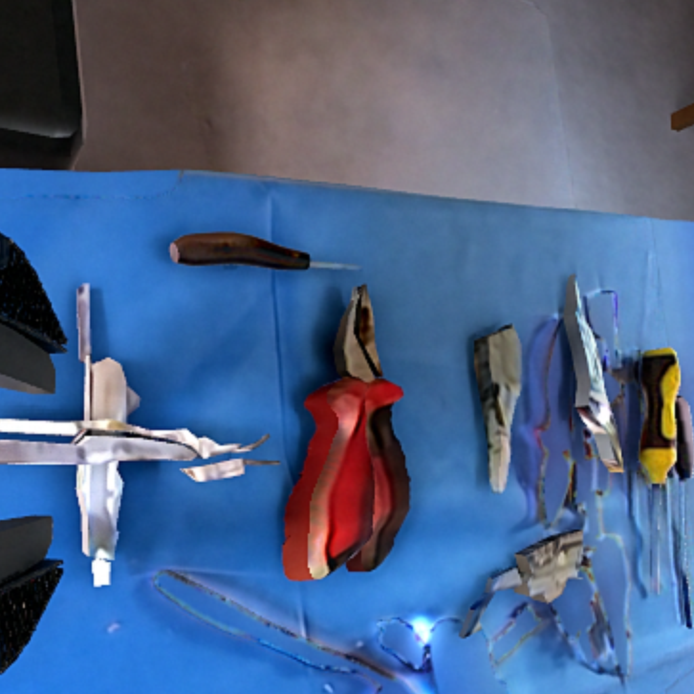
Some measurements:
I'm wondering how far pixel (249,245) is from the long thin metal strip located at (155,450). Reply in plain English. Somewhere around 11.3 centimetres.
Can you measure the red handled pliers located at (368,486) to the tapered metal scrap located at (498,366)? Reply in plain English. It's about 13.9 centimetres.
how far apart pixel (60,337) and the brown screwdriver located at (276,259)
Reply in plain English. Just about 12.9 centimetres.
